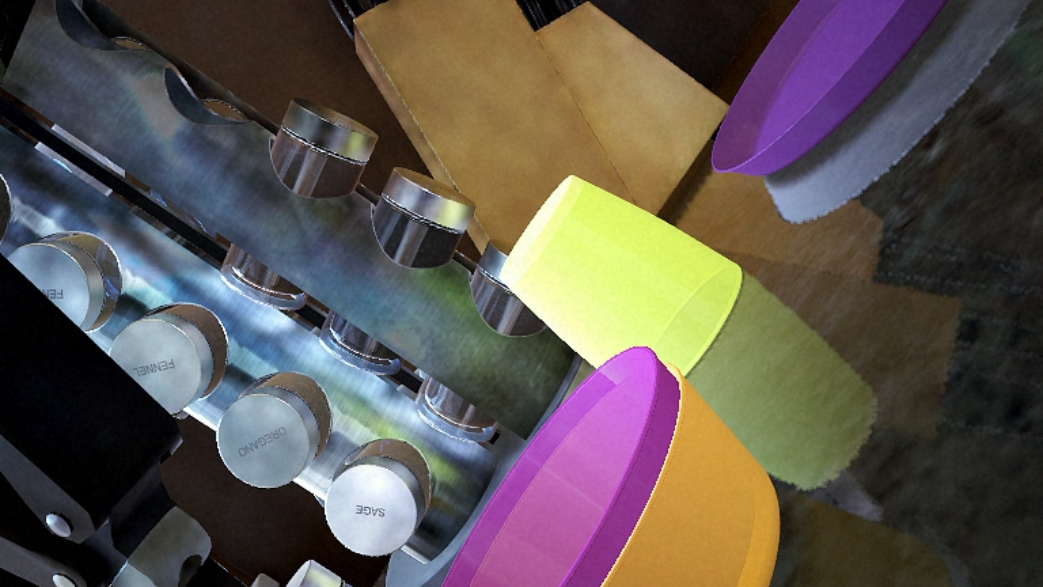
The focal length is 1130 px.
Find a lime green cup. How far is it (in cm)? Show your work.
Position in the image: (681, 302)
Edges: (524, 231), (711, 343)
Size in the image = √((711 - 524)² + (343 - 231)²) = 218 px
Actual size ≈ 9.5 cm
Depth = focal length × actual size / size in the image = 1130 × 9.5 / 218 = 49.2 cm
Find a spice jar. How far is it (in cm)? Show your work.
Position in the image: (389, 510)
Edges: (339, 541), (422, 459)
Size in the image = √((422 - 339)² + (541 - 459)²) = 117 px
Actual size ≈ 5.4 cm
Depth = focal length × actual size / size in the image = 1130 × 5.4 / 117 = 52.2 cm
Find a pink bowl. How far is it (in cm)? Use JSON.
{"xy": [568, 530], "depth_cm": 37.9}
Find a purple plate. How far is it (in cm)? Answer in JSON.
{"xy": [789, 76], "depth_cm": 61.6}
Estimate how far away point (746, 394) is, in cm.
39.6
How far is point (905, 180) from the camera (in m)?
0.388
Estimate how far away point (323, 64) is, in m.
0.784
